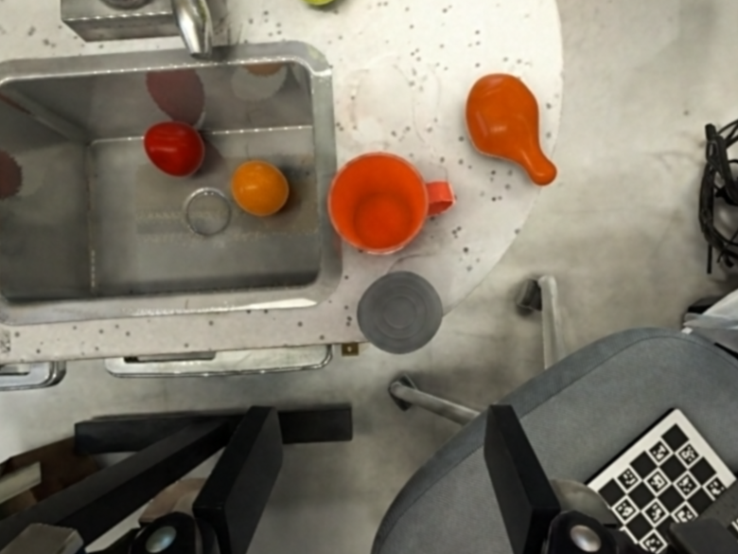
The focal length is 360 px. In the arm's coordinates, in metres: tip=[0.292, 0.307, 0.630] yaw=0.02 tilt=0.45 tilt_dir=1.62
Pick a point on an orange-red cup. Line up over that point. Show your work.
Orange-red cup: at (362, 213)
Spot straight below the gripper: (398, 334)
Offset right in the picture: about -0.020 m
Offset up in the picture: about 0.102 m
Picture right, in the arm's axes = (cos(yaw), sin(yaw)) = (cos(0.02), sin(0.02)) = (1.000, 0.020)
Picture up, in the arm's axes = (-sin(yaw), cos(yaw)) = (-0.020, 1.000)
Move = offset right * picture right + offset up * picture up = -0.020 * (1.000, 0.020) + 0.102 * (-0.020, 1.000) = (-0.022, 0.102) m
Target = tip + move = (0.292, 0.307) + (-0.022, 0.102) = (0.270, 0.409) m
Length of the move = sqrt((-0.022)^2 + 0.102^2) = 0.104 m
Lined up to begin with (within 0.02 m)? 0.104 >= 0.02, so no
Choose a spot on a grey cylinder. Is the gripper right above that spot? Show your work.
Grey cylinder: at (399, 302)
Spot straight below the gripper: (398, 334)
Offset right in the picture: about 0.006 m
Offset up in the picture: about 0.039 m
Picture right, in the arm's axes = (cos(yaw), sin(yaw)) = (cos(0.02), sin(0.02)) = (1.000, 0.020)
Picture up, in the arm's axes = (-sin(yaw), cos(yaw)) = (-0.020, 1.000)
Move = offset right * picture right + offset up * picture up = 0.006 * (1.000, 0.020) + 0.039 * (-0.020, 1.000) = (0.005, 0.039) m
Target = tip + move = (0.292, 0.307) + (0.005, 0.039) = (0.297, 0.346) m
Length of the move = sqrt(0.005^2 + 0.039^2) = 0.039 m
Lined up (within 0.02 m)? 0.039 >= 0.02, so no
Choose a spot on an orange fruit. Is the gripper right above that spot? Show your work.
Orange fruit: at (257, 198)
Spot straight below the gripper: (398, 334)
Offset right in the picture: about -0.107 m
Offset up in the picture: about 0.125 m
Picture right, in the arm's axes = (cos(yaw), sin(yaw)) = (cos(0.02), sin(0.02)) = (1.000, 0.020)
Picture up, in the arm's axes = (-sin(yaw), cos(yaw)) = (-0.020, 1.000)
Move = offset right * picture right + offset up * picture up = -0.107 * (1.000, 0.020) + 0.125 * (-0.020, 1.000) = (-0.110, 0.123) m
Target = tip + move = (0.292, 0.307) + (-0.110, 0.123) = (0.182, 0.430) m
Length of the move = sqrt((-0.110)^2 + 0.123^2) = 0.165 m
Lined up (within 0.02 m)? 0.165 >= 0.02, so no
